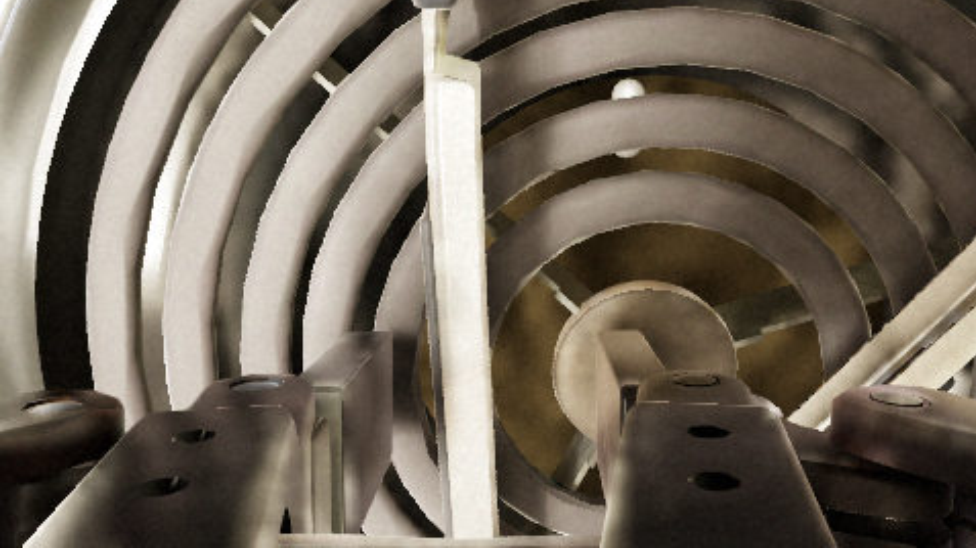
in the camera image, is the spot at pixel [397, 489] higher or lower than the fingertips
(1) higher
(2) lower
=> 2
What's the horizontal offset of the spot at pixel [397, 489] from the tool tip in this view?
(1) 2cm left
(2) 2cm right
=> 1
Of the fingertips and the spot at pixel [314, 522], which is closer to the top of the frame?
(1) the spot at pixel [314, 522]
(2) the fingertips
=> 2
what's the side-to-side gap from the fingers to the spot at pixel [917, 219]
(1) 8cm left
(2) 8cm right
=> 2
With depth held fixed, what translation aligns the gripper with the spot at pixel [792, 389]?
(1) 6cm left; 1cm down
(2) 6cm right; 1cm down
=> 2
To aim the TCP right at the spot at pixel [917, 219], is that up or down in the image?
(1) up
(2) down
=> 1
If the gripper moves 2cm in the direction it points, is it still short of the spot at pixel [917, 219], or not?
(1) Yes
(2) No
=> 1
